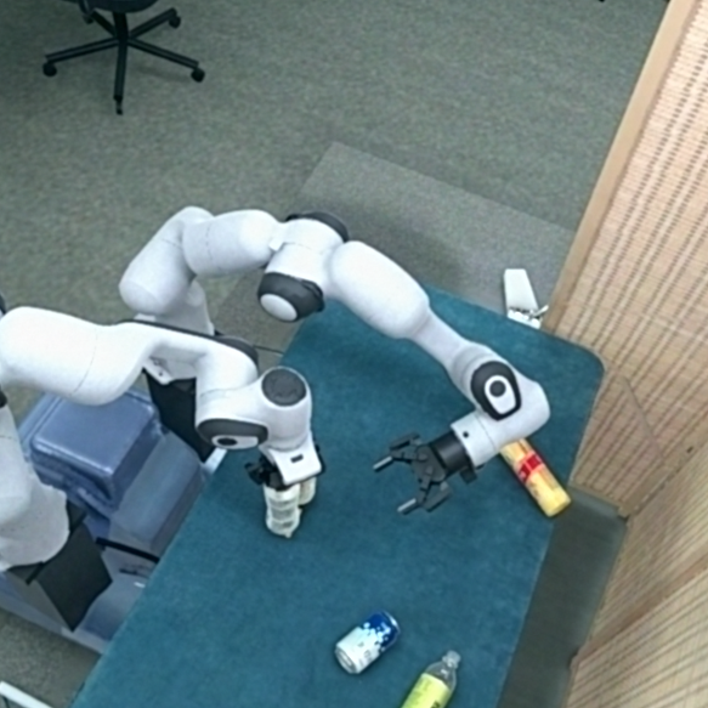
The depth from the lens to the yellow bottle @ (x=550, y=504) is 182 centimeters.
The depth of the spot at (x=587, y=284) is 199 centimeters.
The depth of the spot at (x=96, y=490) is 187 centimeters.
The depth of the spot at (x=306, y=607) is 171 centimeters.
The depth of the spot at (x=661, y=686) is 163 centimeters.
